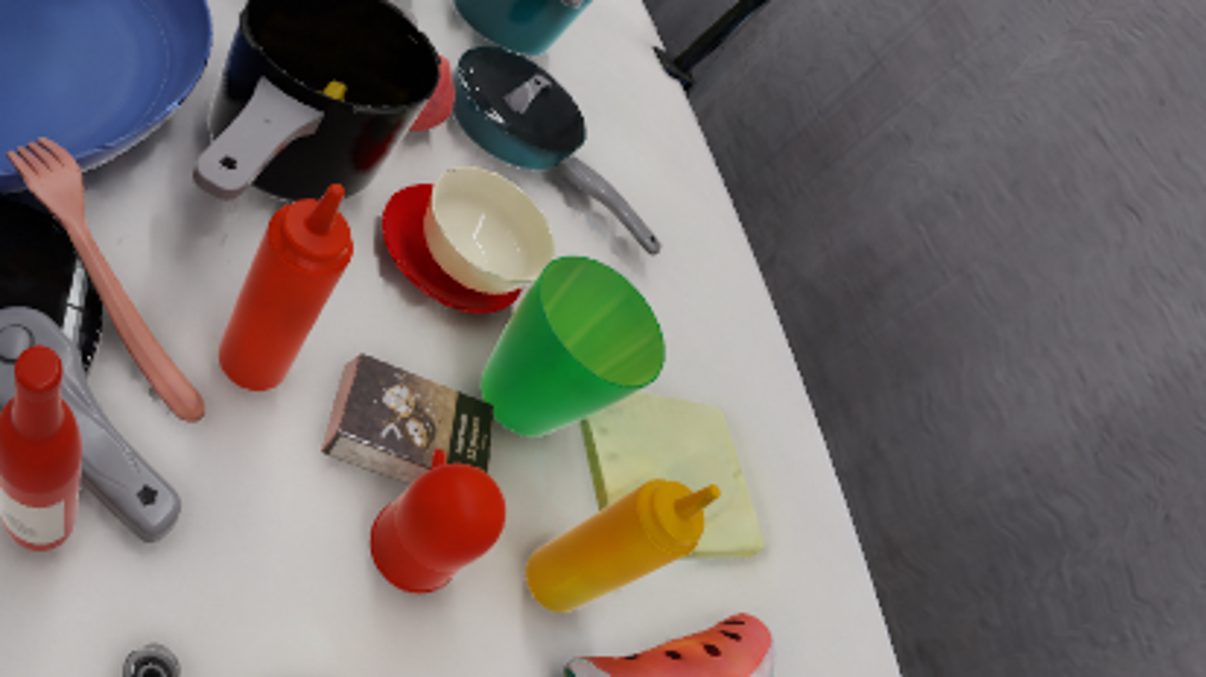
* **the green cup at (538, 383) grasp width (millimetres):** 63
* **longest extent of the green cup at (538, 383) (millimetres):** 100
